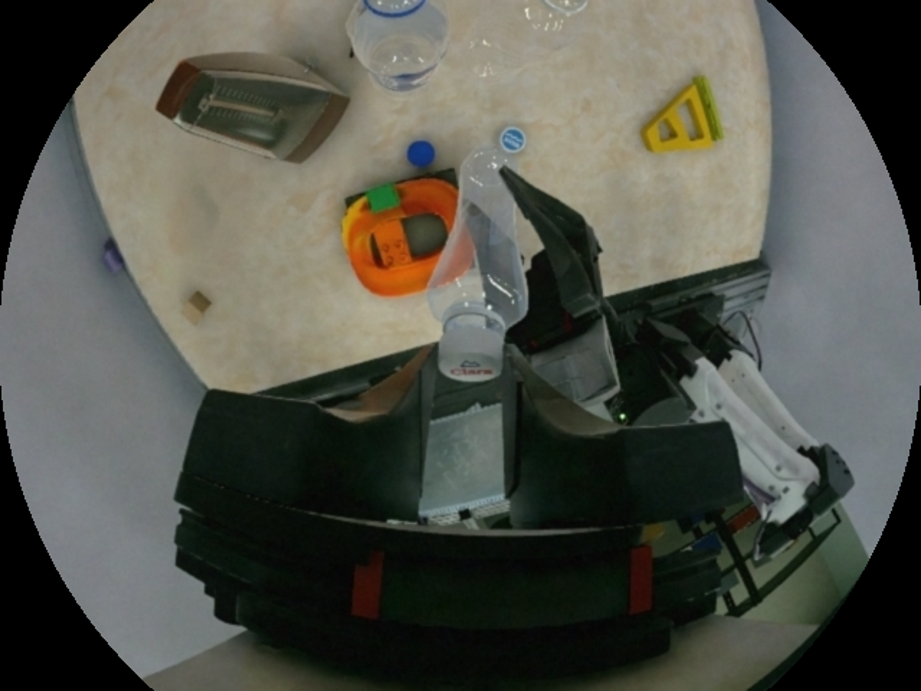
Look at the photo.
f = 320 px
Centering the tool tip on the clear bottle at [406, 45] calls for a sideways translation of 1.6 inches to the left.
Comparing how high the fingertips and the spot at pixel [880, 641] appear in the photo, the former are higher.
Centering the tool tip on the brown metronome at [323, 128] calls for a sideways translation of 6.0 inches to the left.
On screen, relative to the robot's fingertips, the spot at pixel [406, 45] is higher.
